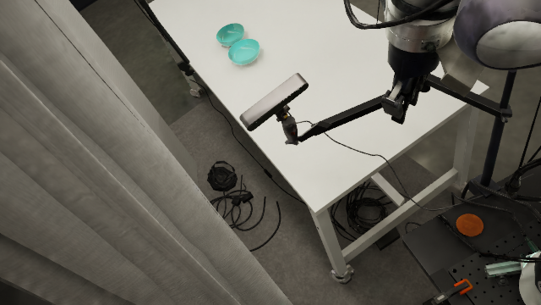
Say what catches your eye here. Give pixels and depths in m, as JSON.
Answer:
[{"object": "round orange coaster", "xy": [469, 226], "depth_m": 1.135}, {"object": "teal bowl", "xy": [247, 55], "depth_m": 1.934}]

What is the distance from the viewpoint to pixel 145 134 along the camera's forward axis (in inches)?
15.14

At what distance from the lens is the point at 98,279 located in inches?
16.38

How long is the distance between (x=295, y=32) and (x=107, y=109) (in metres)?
1.698

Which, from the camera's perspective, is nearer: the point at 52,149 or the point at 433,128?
the point at 52,149

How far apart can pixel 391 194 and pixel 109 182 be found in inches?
68.43

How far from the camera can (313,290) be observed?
6.485 ft

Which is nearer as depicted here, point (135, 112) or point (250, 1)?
point (135, 112)

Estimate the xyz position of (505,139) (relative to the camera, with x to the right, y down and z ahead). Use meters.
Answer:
(1.202, -0.067, 2.163)

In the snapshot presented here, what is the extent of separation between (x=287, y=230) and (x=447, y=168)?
0.878m

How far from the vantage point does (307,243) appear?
2.122 meters

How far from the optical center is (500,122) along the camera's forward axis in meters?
0.964

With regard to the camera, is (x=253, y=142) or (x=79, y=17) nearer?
(x=79, y=17)

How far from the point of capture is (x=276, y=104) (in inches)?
37.19

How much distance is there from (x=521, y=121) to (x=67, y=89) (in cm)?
238.5

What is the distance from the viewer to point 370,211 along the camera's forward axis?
2131 millimetres

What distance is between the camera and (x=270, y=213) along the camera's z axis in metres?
2.279

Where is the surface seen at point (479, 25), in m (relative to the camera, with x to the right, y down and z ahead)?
(0.204, -0.123, 0.411)
